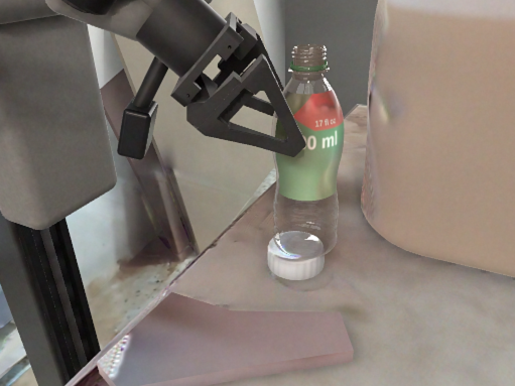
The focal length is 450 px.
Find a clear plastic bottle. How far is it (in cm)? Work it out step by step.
Position in the image: (315, 176)
Edges: (299, 257), (315, 44)
Size in pixels = sqrt((315 - 299)^2 + (257 - 44)^2) = 214 px
Actual size: about 18.7 cm
Depth = focal length * actual size / size in pixels = 450 * 18.7 / 214 = 39.3 cm
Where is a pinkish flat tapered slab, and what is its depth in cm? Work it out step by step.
Position in the image: (140, 364)
Edges: (105, 353), (340, 313)
Size in pixels = sqrt((340 - 105)^2 + (353 - 313)^2) = 238 px
Actual size: about 18.9 cm
Depth = focal length * actual size / size in pixels = 450 * 18.9 / 238 = 35.7 cm
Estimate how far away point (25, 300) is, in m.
0.82
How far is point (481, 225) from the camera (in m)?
0.40
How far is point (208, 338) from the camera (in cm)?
35.4
